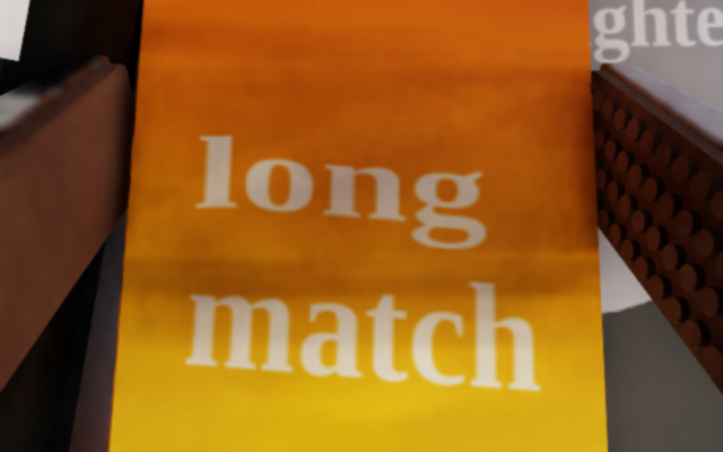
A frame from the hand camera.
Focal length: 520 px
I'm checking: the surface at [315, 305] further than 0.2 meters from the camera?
no
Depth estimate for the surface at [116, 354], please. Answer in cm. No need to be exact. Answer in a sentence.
The surface at [116, 354] is at a depth of 7 centimeters.
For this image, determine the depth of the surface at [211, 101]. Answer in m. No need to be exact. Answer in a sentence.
The distance from the camera to the surface at [211, 101] is 0.08 meters.
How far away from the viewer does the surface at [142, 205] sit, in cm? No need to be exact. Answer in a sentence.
The depth of the surface at [142, 205] is 8 centimeters.
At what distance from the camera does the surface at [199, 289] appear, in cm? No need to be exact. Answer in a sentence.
The camera is separated from the surface at [199, 289] by 8 centimeters.
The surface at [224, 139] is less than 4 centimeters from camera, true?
no
